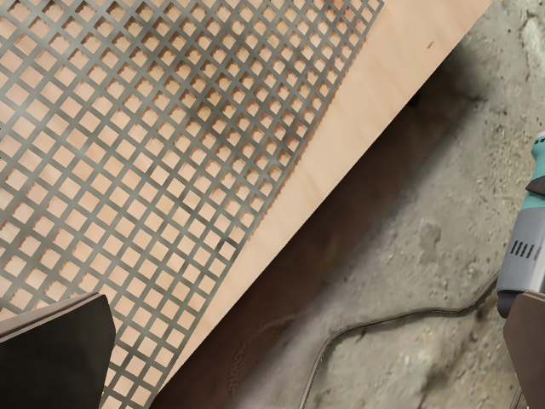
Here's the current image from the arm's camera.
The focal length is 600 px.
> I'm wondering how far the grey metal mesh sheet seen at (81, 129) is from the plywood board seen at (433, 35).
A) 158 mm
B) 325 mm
B
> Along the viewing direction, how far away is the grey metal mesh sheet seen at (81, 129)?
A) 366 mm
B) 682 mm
A
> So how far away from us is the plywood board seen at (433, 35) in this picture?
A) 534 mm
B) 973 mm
A
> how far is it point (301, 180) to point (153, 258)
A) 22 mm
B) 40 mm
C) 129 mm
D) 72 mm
C
